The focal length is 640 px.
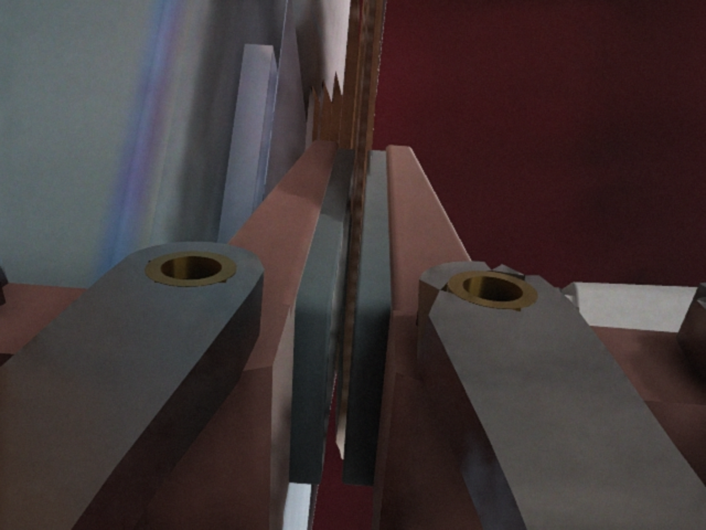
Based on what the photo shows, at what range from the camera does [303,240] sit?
0.064 m

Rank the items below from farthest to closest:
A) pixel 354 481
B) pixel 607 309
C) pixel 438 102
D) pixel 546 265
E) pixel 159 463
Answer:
pixel 438 102 → pixel 546 265 → pixel 607 309 → pixel 354 481 → pixel 159 463

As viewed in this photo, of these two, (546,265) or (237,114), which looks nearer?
(237,114)

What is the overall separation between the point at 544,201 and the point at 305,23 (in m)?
0.575

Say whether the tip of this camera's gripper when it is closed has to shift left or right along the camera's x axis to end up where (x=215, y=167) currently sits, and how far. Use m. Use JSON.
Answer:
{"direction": "left", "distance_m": 0.025}

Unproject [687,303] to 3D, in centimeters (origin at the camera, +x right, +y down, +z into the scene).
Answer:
(18.1, 2.1, 34.8)

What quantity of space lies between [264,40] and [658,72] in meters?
0.724

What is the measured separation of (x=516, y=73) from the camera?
2.430 feet

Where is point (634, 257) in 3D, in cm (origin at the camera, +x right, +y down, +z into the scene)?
(29.6, -0.8, 67.6)

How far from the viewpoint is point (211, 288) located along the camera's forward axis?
0.040 metres

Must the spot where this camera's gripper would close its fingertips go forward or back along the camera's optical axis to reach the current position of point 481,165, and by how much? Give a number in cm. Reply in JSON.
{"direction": "forward", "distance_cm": 60.8}

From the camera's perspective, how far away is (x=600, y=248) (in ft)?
2.223

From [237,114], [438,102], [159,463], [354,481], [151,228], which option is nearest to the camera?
[159,463]

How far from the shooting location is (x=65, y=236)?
0.079 m

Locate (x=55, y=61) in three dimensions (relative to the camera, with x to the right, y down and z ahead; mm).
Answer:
(-41, -28, 90)

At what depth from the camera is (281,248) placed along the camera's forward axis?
6.1 cm

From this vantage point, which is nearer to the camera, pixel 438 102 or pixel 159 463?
pixel 159 463

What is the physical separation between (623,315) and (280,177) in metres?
0.265

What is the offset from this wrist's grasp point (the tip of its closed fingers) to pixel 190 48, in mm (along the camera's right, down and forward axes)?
(-24, -21, -18)

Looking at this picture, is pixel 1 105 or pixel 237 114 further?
pixel 237 114

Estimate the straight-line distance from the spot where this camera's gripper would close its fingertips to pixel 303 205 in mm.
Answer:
36

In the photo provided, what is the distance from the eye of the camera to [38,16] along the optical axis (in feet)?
0.306

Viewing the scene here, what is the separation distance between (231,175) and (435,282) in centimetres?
8.2

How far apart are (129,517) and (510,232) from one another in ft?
2.290

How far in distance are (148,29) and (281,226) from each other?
0.134 ft

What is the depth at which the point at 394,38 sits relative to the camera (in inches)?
29.42

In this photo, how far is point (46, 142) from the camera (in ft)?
0.279
